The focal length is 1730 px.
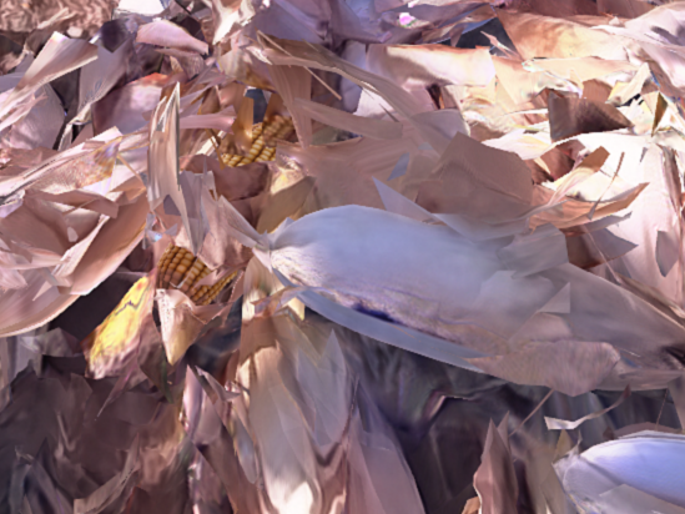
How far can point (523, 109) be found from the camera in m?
1.137

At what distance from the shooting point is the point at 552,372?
102.2 centimetres

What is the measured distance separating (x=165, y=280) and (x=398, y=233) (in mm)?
178

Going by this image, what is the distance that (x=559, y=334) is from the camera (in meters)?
1.018

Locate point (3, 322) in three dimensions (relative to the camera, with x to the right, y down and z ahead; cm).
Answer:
(-21.9, 4.2, 112.0)

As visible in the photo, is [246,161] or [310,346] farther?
[246,161]

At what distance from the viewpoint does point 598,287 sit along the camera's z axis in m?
1.037

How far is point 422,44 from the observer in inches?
46.91

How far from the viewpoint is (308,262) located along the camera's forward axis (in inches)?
40.47

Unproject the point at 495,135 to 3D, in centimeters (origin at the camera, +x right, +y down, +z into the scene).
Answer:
(10.1, -8.0, 113.8)

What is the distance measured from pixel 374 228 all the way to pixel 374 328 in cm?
6.2

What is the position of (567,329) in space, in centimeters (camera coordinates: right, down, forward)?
(13.2, 4.3, 101.9)

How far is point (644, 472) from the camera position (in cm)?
100.2

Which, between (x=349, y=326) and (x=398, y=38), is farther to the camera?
(x=398, y=38)

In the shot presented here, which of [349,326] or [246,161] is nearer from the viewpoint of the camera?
[349,326]

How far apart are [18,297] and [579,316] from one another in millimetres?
360

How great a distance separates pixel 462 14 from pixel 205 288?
0.258 meters

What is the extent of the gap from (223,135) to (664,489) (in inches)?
15.61

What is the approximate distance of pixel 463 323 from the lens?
3.334ft

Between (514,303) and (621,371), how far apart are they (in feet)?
0.257

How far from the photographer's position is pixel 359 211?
103.5cm
